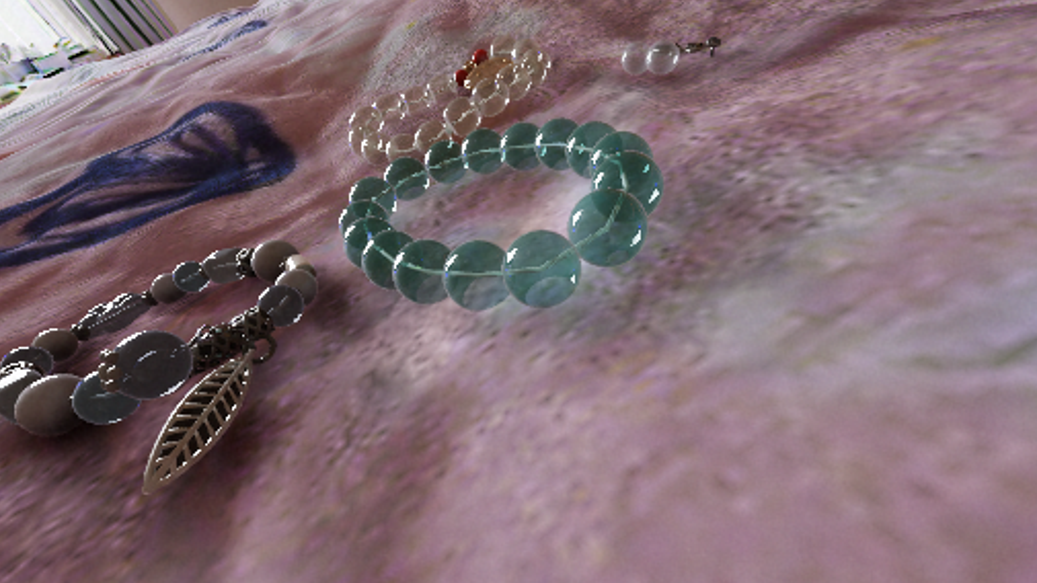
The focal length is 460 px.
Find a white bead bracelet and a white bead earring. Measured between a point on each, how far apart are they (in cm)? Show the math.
White bead bracelet: at (506, 76), depth ~ 13.2 cm
White bead earring: at (666, 60), depth ~ 11.3 cm
Gap in the image plane ~ 3.9 cm
Depth gap = 13.2 - 11.3 = 1.9 cm
Straight-line distance = sqrt(gap in the image plane**2 + depth gap**2) = sqrt(3.9**2 + 1.9**2) = 4.3 cm
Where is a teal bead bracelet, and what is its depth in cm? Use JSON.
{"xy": [483, 284], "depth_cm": 6.7}
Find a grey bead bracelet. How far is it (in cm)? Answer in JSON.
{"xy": [107, 403], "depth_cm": 7.2}
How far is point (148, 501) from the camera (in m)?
0.061
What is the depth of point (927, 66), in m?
0.072
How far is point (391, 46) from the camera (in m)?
0.217
